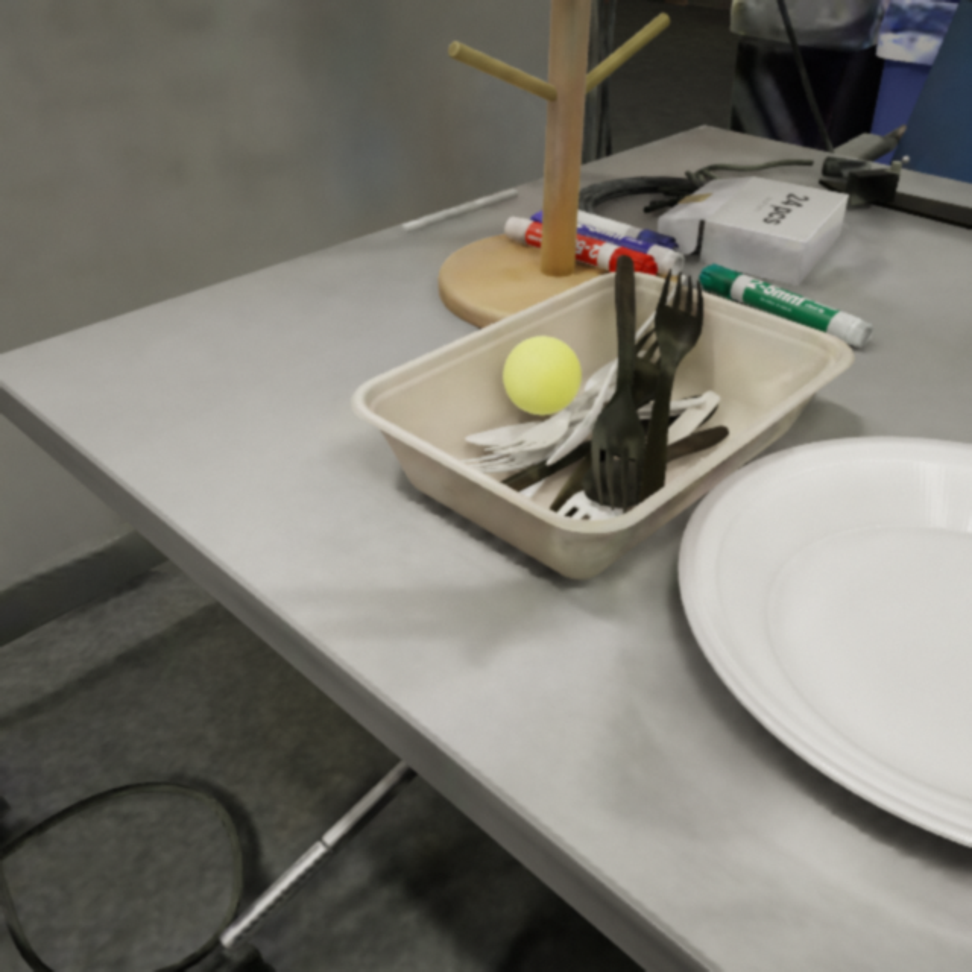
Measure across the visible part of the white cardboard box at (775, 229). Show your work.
True size ≈ 12.2 cm
Endpoints: (672, 206), (833, 242)
Apparent size = sqrt((833 - 672)^2 + (242 - 206)^2) = 165 px
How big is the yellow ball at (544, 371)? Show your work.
True size ≈ 3.8 cm
Endpoints: (514, 402), (569, 347)
Apparent size = sqrt((569 - 514)^2 + (402 - 347)^2) = 78 px
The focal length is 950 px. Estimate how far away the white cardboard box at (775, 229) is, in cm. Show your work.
Distance from the camera = focal length * true size / apparent size = 950 * 12.2 / 165 = 70.2 cm
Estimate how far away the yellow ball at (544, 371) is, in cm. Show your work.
Distance from the camera = focal length * true size / apparent size = 950 * 3.8 / 78 = 46.3 cm
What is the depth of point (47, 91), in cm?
104.8
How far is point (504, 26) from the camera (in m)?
1.487
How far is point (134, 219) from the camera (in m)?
1.179
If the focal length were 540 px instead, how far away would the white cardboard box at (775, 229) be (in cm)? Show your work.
Distance from the camera = focal length * true size / apparent size = 540 * 12.2 / 165 = 39.9 cm
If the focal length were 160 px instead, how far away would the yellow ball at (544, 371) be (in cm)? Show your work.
Distance from the camera = focal length * true size / apparent size = 160 * 3.8 / 78 = 7.8 cm
